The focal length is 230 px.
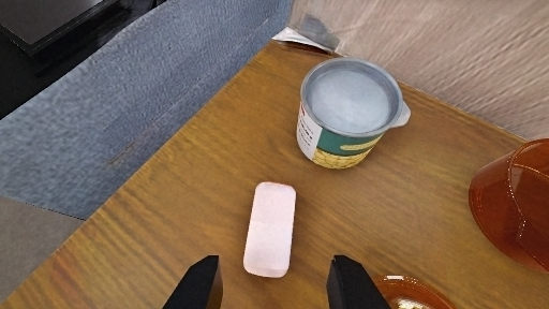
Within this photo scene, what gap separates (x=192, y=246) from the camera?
16.5 cm

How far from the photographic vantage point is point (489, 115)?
0.655 ft

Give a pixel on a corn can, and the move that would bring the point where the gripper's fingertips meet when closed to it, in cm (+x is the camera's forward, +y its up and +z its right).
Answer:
[332, 152], offset (5.4, 5.5, 4.2)

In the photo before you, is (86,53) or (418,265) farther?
(86,53)

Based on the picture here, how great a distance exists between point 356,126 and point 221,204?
115mm

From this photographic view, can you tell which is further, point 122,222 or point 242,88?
point 242,88

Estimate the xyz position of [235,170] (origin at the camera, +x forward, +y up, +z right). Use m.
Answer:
(0.190, -0.013, -0.033)

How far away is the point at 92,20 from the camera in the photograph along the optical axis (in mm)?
234

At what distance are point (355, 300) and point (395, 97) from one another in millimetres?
126

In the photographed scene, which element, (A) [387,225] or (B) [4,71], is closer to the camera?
(A) [387,225]

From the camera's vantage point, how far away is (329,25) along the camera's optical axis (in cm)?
22.6

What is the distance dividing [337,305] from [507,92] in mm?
211

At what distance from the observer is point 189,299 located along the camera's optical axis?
0.085 m

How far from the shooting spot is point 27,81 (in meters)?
0.217

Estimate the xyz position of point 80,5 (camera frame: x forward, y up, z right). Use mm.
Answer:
(238, 156, -203)

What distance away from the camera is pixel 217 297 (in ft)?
0.321

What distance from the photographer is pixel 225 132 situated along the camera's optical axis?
0.206m

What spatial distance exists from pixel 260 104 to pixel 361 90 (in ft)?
0.312
